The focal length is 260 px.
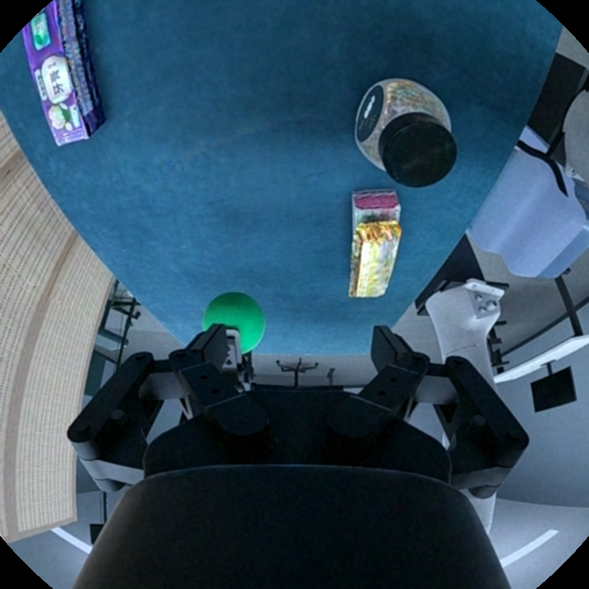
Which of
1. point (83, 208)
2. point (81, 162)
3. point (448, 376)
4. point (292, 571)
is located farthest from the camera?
point (83, 208)

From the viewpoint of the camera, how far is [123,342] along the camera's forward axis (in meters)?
1.01

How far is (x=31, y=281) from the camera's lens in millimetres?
629

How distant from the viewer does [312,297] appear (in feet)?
1.90

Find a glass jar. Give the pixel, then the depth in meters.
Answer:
(412,98), 0.152 meters

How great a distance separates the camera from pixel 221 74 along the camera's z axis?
189 millimetres

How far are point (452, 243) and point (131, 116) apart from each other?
519 millimetres

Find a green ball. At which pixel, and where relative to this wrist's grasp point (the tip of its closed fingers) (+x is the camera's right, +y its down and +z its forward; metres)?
(226,307), offset (-0.065, -0.013, 0.079)

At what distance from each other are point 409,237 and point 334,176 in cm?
17.5

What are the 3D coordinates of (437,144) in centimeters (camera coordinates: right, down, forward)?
(11.0, -11.5, 15.8)

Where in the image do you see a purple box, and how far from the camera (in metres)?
(82,113), 0.161 metres

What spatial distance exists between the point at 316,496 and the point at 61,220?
1.28m

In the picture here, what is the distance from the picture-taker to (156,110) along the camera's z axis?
21.4 cm

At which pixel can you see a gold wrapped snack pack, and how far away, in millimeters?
(376, 252), 335 millimeters

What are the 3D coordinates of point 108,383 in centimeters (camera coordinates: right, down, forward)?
(-6.8, 3.3, 7.6)

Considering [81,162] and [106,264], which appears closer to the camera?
[81,162]

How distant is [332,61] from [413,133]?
0.12 metres

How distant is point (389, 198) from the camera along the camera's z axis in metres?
0.31

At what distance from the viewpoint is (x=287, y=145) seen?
26.9 centimetres

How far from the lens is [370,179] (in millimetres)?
307

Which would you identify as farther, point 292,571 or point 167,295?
point 167,295
